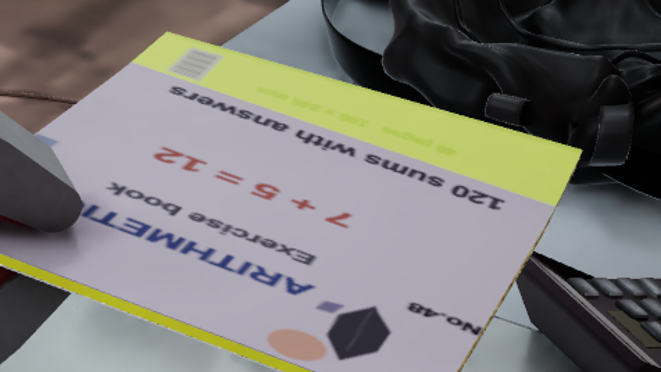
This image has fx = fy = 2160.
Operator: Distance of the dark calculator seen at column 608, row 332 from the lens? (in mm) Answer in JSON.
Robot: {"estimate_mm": 1015}
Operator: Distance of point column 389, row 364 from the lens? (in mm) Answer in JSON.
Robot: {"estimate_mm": 741}
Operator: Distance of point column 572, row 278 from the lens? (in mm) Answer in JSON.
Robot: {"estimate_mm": 1104}
